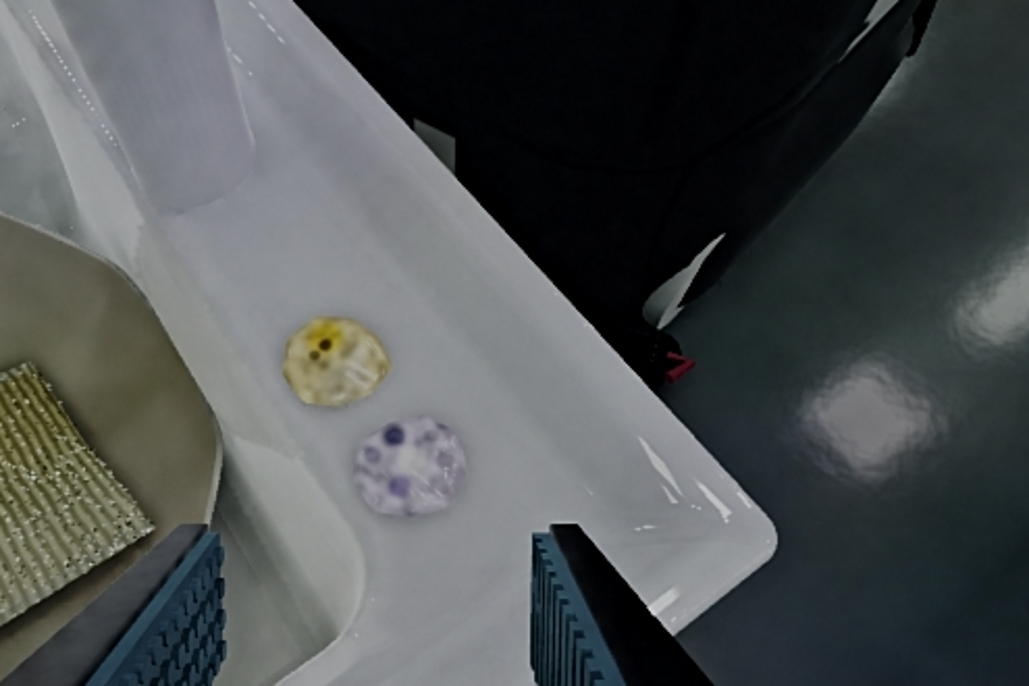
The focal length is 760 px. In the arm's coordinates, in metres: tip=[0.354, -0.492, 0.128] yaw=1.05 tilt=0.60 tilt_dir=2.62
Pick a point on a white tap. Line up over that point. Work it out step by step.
White tap: at (183, 77)
Spot straight below the gripper: (398, 670)
Error right in the image ≈ -0.076 m
Error up in the image ≈ 0.186 m
Image right, in the arm's axes = (cos(yaw), sin(yaw)) = (cos(1.05), sin(1.05)) = (0.498, 0.867)
Image up, in the arm's axes = (-sin(yaw), cos(yaw)) = (-0.867, 0.498)
Move = error right × image right + error up × image up = -0.076 × (0.498, 0.867) + 0.186 × (-0.867, 0.498) = (-0.199, 0.027) m
Goal = tip + move = (0.354, -0.492) + (-0.199, 0.027) = (0.155, -0.465) m
Length of the move = √((-0.199)² + 0.027²) = 0.201 m
Lined up to begin with (within 0.02 m)? 0.201 ≥ 0.02, so no
